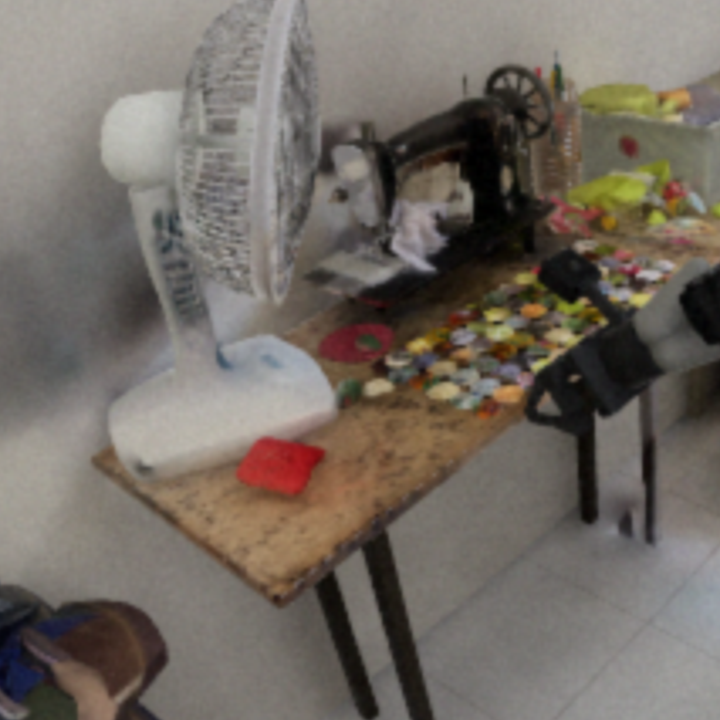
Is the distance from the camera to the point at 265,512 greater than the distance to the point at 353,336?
no

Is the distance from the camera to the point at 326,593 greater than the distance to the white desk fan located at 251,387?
yes

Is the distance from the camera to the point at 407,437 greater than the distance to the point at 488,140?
no

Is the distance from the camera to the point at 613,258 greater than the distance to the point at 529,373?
yes

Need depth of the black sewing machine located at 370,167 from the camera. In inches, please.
45.9 inches

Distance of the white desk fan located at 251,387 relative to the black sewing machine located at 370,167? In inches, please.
12.9 inches

